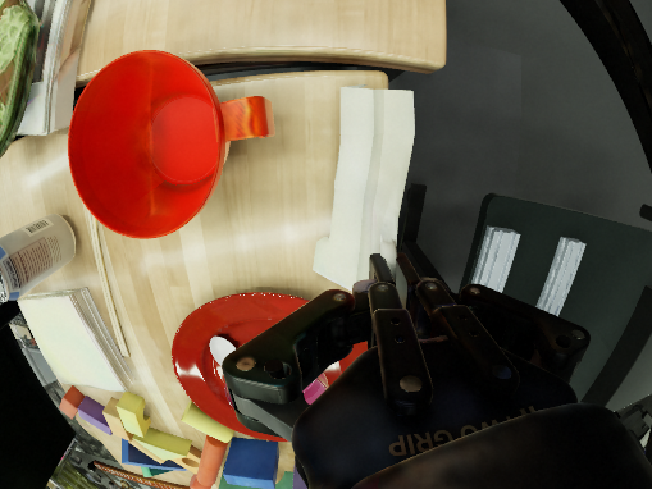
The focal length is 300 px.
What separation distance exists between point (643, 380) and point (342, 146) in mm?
1146

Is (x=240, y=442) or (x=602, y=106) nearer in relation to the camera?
(x=240, y=442)

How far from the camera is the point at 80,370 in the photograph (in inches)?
12.87

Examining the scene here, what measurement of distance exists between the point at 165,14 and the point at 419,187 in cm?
108.2

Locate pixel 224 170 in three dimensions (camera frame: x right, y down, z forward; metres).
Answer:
(-0.092, -0.067, 0.262)

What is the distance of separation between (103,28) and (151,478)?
891 mm

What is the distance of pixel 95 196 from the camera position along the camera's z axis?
0.628 ft

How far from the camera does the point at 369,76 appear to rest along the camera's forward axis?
23.2 centimetres

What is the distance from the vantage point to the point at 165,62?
6.47 inches

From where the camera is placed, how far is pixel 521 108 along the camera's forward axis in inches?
43.37

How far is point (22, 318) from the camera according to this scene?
67.9 cm

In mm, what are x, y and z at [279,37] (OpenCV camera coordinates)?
(-40, -178, 218)

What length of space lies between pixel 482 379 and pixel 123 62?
0.838 feet

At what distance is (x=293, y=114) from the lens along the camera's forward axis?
244 mm

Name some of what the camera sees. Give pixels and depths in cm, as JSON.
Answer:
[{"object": "red cylinder block", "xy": [209, 476], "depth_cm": 39.2}, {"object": "red container", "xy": [173, 124], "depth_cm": 24.1}, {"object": "blue block", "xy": [245, 452], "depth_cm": 38.2}, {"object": "white napkin", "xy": [377, 200], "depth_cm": 18.9}, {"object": "drink can", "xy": [19, 252], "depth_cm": 19.2}, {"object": "wooden chopstick", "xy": [104, 274], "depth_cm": 29.5}]

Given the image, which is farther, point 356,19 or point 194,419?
point 194,419

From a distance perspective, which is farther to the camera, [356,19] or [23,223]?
[23,223]

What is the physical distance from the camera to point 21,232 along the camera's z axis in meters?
0.205
